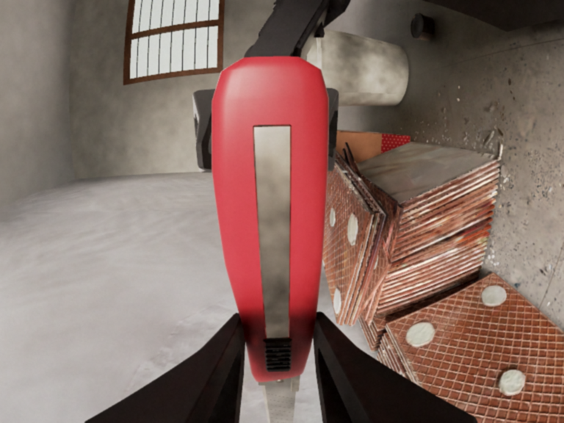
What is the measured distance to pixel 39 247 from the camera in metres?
0.871

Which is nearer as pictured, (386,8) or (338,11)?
(338,11)

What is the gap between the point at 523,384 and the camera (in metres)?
0.200

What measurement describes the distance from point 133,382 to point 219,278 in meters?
0.417

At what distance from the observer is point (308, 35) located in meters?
0.275

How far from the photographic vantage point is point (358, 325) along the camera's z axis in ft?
1.822

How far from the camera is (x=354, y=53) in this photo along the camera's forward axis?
708 millimetres

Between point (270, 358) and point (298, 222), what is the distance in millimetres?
64

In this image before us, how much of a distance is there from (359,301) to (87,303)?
2.269 feet

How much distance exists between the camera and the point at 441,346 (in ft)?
1.098

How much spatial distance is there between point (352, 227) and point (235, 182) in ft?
1.315

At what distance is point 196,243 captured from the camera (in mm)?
1007

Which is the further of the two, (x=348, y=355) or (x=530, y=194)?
(x=530, y=194)

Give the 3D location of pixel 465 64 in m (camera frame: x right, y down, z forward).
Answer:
(0.421, -0.336, 0.459)

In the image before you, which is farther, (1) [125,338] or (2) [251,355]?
(1) [125,338]

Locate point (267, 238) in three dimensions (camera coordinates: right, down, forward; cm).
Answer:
(-0.4, 0.7, 7.3)

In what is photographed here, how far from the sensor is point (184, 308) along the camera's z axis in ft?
2.025

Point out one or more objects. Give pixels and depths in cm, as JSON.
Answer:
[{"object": "red utility knife", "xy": [275, 150], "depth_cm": 6.2}, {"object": "tile", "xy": [459, 199], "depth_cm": 41.6}]
